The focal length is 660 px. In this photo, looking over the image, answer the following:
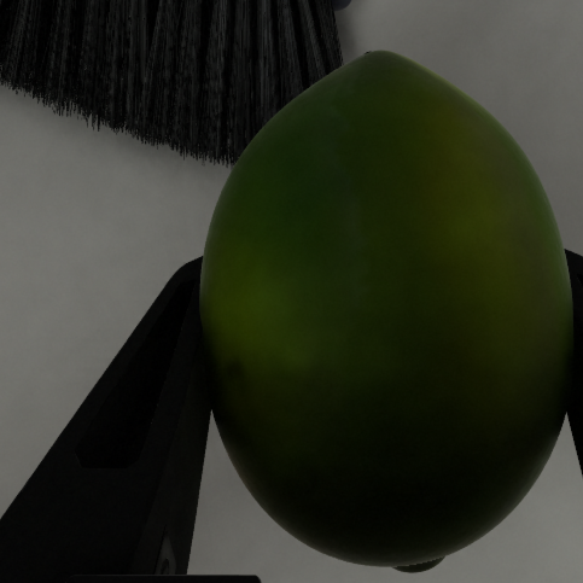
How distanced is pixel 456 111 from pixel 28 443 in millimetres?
217

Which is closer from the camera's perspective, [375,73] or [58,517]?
[58,517]

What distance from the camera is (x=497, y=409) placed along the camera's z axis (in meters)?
0.087

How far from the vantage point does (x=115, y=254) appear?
0.249 m

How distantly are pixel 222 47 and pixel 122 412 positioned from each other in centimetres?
13.3

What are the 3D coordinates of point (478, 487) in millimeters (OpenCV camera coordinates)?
(26, 27, 90)

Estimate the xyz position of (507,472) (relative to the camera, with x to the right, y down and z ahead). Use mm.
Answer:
(31, 26, 91)

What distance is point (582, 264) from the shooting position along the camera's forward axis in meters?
0.113

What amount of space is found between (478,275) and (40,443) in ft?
0.704

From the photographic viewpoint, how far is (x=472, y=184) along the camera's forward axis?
0.295 feet

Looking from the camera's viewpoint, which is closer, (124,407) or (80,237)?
(124,407)

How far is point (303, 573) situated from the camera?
25.0 centimetres

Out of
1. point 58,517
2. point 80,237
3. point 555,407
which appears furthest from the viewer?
point 80,237

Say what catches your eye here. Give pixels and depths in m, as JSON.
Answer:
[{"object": "green lime", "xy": [418, 374], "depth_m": 0.084}, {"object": "brush", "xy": [234, 53], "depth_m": 0.195}]

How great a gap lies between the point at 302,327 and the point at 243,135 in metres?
0.119

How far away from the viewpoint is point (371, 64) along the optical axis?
0.105 metres

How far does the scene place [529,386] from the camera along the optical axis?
0.294ft

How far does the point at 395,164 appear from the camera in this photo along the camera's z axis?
0.089 metres
